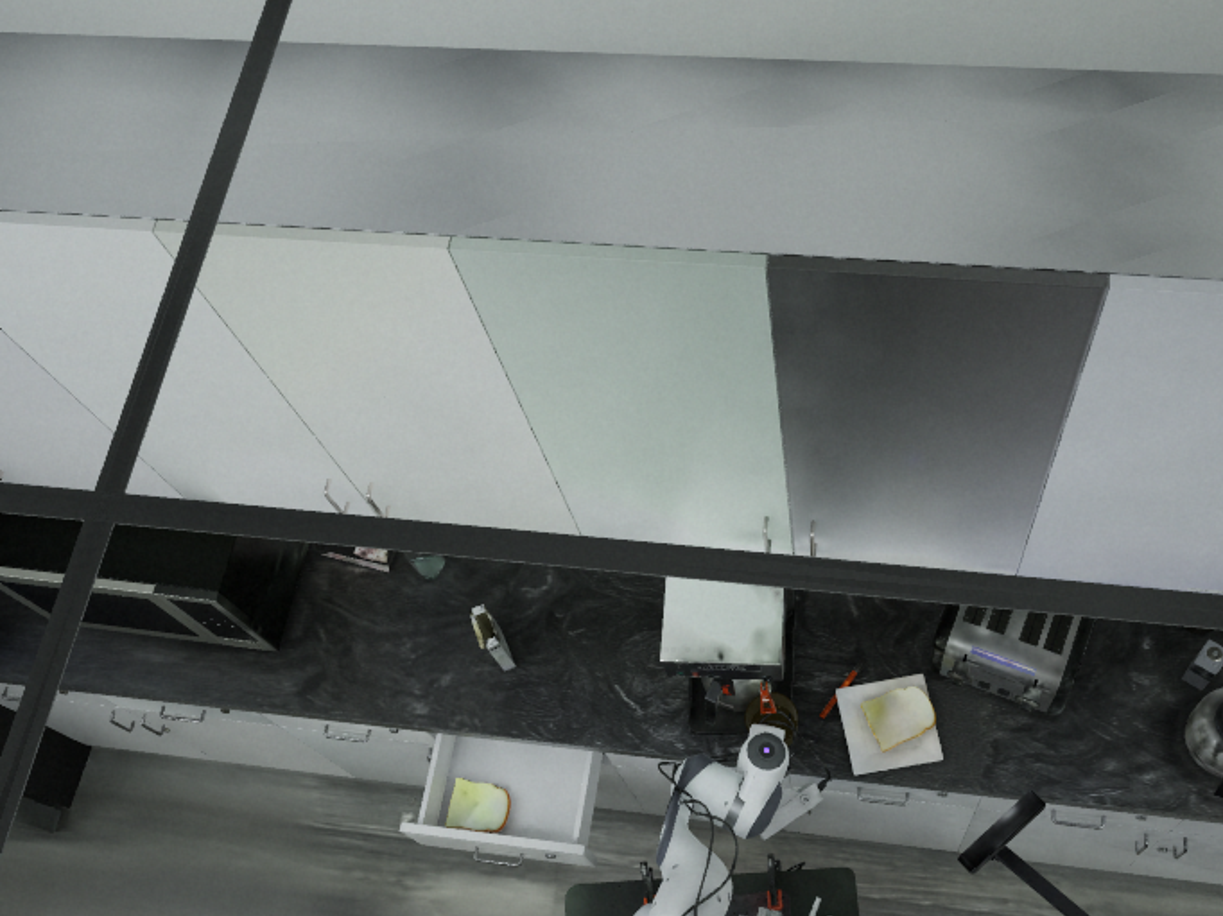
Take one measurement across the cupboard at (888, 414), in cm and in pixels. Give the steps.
Real span ≈ 39.5 cm
Edge pixels: (780, 408), (1063, 424)
Span in pixels = √((1063 − 780)² + (424 − 408)²) = 283 px
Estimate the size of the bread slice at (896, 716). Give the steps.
Real span ≈ 13.2 cm
Edge pixels: (871, 728), (930, 701)
Span in pixels = √((930 − 871)² + (728 − 701)²) = 65 px
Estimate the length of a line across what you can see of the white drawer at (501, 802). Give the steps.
Real span ≈ 36.7 cm
Edge pixels: (423, 794), (593, 813)
Span in pixels = √((593 − 423)² + (813 − 794)²) = 171 px
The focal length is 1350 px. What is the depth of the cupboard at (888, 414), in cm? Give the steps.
Distance = focal length × real span ÷ span in pixels = 1350 × 39.5 ÷ 283 = 188.4 cm
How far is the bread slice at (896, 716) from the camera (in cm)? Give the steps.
Distance = focal length × real span ÷ span in pixels = 1350 × 13.2 ÷ 65 = 274.2 cm
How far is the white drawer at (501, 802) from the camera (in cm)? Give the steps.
Distance = focal length × real span ÷ span in pixels = 1350 × 36.7 ÷ 171 = 289.7 cm
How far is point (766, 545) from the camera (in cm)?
235.4
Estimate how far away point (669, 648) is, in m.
2.436
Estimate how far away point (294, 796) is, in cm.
373.7
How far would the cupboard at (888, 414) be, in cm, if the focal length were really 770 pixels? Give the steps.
Distance = focal length × real span ÷ span in pixels = 770 × 39.5 ÷ 283 = 107.5 cm
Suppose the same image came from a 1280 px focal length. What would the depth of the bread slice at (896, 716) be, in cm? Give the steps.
Distance = focal length × real span ÷ span in pixels = 1280 × 13.2 ÷ 65 = 259.9 cm
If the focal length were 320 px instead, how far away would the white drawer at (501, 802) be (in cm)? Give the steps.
Distance = focal length × real span ÷ span in pixels = 320 × 36.7 ÷ 171 = 68.7 cm
